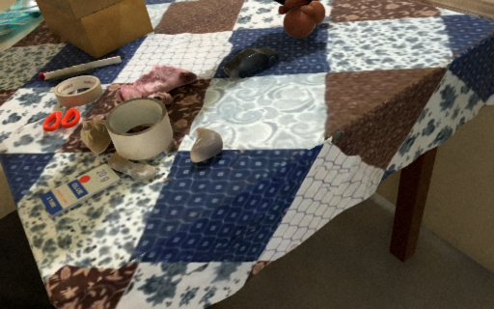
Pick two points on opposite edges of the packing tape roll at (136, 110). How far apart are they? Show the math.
Physical size: about 8.3 cm
Edges: (112, 141), (172, 136)
Size in pixels = sqrt((172 - 112)^2 + (141 - 136)^2) = 60 px
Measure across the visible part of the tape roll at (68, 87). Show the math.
Physical size: about 7.8 cm
Edges: (57, 98), (100, 84)
Size in pixels = sqrt((100 - 57)^2 + (98 - 84)^2) = 45 px
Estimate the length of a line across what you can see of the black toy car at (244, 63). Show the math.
Physical size: about 10.1 cm
Edges: (225, 72), (274, 50)
Size in pixels = sqrt((274 - 225)^2 + (72 - 50)^2) = 54 px
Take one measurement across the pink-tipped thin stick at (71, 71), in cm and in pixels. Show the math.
Physical size: about 16.8 cm
Edges: (40, 78), (121, 60)
Size in pixels = sqrt((121 - 40)^2 + (78 - 60)^2) = 83 px
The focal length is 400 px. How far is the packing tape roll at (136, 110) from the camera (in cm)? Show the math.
Depth = focal length * physical size / size in pixels = 400 * 8.3 / 60 = 55.3 cm
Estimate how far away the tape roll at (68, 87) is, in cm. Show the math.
Depth = focal length * physical size / size in pixels = 400 * 7.8 / 45 = 69.3 cm
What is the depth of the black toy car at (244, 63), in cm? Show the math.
Depth = focal length * physical size / size in pixels = 400 * 10.1 / 54 = 74.8 cm
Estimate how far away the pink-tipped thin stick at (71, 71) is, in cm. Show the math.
Depth = focal length * physical size / size in pixels = 400 * 16.8 / 83 = 81.0 cm
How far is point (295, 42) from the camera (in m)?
0.795
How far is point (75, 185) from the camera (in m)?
0.563
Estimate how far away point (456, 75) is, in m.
0.695
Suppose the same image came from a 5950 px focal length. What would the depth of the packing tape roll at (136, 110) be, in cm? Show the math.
Depth = focal length * physical size / size in pixels = 5950 * 8.3 / 60 = 823.1 cm
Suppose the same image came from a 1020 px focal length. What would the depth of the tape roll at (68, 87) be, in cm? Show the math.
Depth = focal length * physical size / size in pixels = 1020 * 7.8 / 45 = 176.8 cm
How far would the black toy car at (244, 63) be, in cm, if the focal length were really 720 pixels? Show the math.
Depth = focal length * physical size / size in pixels = 720 * 10.1 / 54 = 134.7 cm
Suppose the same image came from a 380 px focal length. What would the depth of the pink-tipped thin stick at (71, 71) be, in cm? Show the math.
Depth = focal length * physical size / size in pixels = 380 * 16.8 / 83 = 76.9 cm
